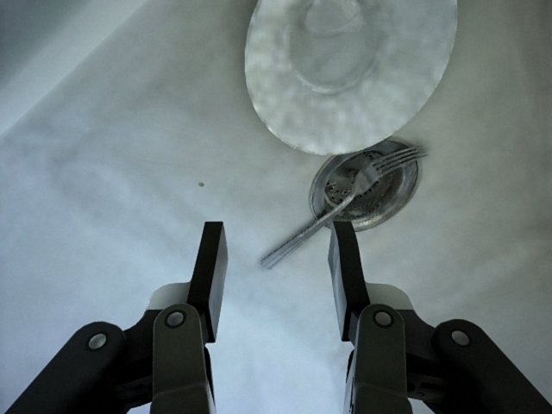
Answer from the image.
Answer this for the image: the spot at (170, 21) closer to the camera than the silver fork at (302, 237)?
yes
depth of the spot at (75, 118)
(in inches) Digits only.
9.1
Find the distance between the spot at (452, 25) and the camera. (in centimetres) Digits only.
21.3
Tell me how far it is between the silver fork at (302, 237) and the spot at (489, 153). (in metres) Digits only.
0.207
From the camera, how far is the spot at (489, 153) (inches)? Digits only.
13.5
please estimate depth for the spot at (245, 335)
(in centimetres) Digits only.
35.1
